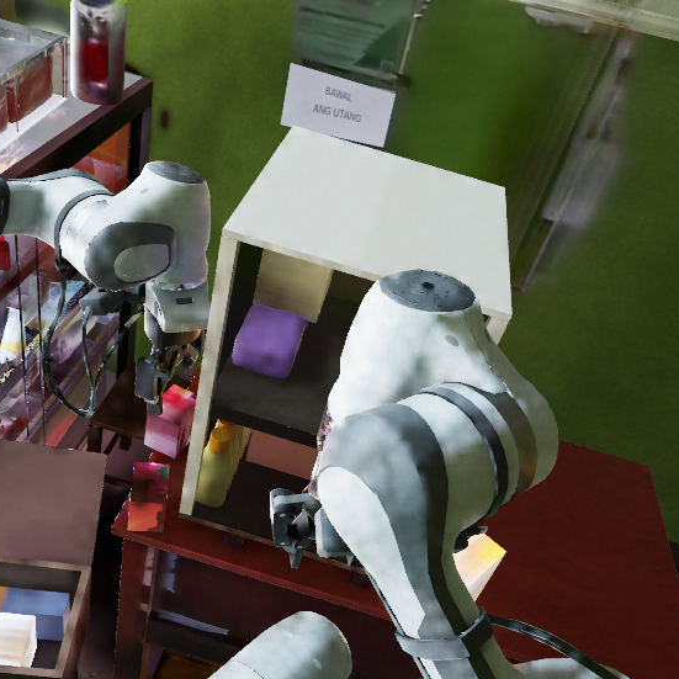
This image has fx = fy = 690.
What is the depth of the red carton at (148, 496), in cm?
91.3
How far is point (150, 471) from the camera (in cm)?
94.1
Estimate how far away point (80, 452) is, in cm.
117.8
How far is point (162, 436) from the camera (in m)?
1.029
